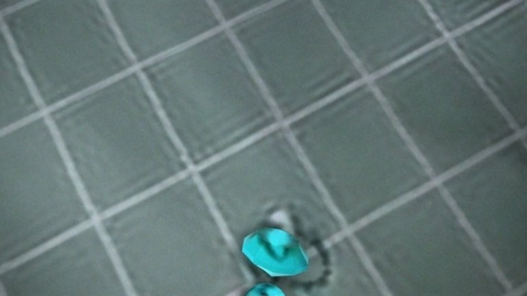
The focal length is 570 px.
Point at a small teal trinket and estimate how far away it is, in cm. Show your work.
Position in the image: (263, 246)
Endpoints: (251, 233), (304, 271)
Apparent size = √((304 - 251)² + (271 - 233)²) = 65 px
True size ≈ 2.2 cm
Distance = focal length × true size / apparent size = 570 × 2.2 / 65 = 19.3 cm
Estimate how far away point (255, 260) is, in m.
0.184
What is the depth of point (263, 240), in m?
0.186
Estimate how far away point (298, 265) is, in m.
0.185
